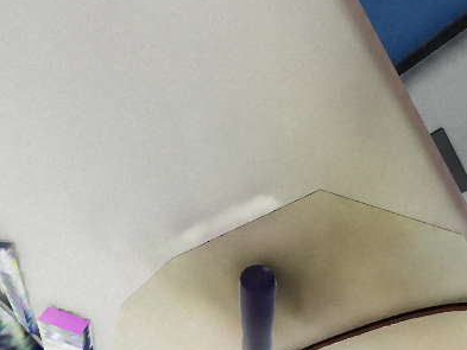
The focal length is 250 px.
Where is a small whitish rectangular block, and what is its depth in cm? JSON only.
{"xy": [77, 348], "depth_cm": 13.5}
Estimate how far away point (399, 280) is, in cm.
8.7
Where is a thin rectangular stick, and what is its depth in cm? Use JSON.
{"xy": [17, 293], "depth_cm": 11.8}
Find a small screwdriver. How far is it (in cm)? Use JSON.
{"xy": [259, 315], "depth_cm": 8.6}
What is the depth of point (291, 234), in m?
0.082
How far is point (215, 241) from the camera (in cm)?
8.8
